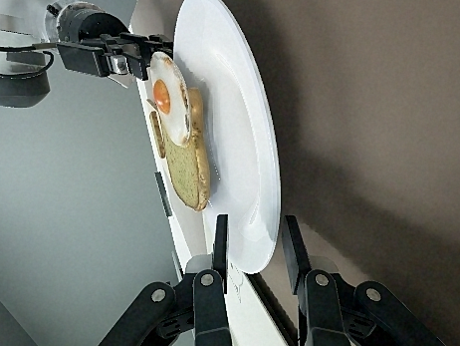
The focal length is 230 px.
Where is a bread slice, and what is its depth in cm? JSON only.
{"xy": [194, 190], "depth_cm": 26.8}
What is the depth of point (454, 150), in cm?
6.9
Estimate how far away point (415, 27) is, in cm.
7.1
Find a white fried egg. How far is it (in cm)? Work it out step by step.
Position in the image: (160, 72)
Endpoints: (160, 52), (183, 144)
Span in pixels = √((183 - 160)² + (144 - 52)²) = 95 px
Actual span ≈ 9.5 cm
Depth = focal length × actual span / span in pixels = 230 × 9.5 / 95 = 23.0 cm
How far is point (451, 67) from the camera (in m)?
0.065
